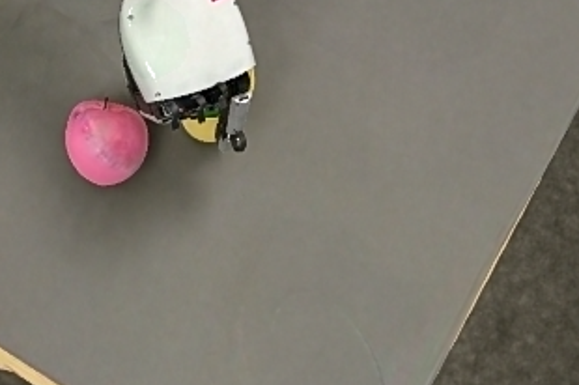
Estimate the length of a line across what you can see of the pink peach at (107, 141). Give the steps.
Actual span ≈ 7.3 cm
Edge pixels: (65, 141), (147, 141)
Span in the image = 147 - 65 = 82 px
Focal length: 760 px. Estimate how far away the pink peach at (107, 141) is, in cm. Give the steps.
Distance = focal length * actual span / span in the image = 760 * 7.3 / 82 = 67.7 cm
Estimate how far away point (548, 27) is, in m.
0.780
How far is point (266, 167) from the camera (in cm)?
74.4
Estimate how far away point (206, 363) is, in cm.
70.3
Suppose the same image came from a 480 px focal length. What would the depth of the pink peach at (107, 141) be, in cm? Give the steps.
Distance = focal length * actual span / span in the image = 480 * 7.3 / 82 = 42.7 cm
